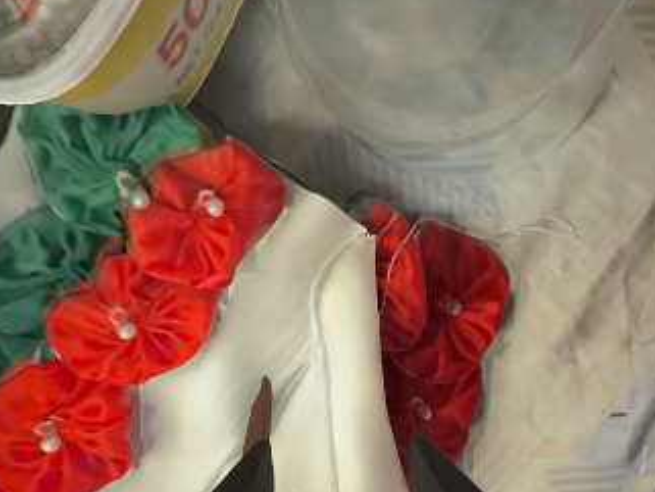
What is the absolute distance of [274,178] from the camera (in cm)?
16.8

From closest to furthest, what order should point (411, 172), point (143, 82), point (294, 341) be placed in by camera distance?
point (143, 82) < point (294, 341) < point (411, 172)

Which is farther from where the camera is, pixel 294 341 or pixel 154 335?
pixel 294 341

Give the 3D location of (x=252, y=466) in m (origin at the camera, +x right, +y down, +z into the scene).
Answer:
(-0.015, 0.045, 0.083)

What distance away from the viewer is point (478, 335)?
19.5 cm

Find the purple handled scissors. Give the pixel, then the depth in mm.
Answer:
(262,417), 175 mm

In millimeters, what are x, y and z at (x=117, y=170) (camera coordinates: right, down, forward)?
(-74, -25, 162)

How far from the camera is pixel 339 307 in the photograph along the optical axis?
172 mm

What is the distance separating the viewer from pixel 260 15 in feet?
0.687

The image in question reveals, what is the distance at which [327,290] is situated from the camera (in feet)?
0.574

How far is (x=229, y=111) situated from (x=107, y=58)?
0.296ft

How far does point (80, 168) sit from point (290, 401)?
12.2cm

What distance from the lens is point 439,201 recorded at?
207mm

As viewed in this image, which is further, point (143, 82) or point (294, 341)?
point (294, 341)

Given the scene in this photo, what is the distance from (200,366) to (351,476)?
0.080 m

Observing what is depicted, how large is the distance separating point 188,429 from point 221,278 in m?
0.074

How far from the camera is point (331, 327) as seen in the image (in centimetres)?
17.4

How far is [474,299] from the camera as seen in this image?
197 mm
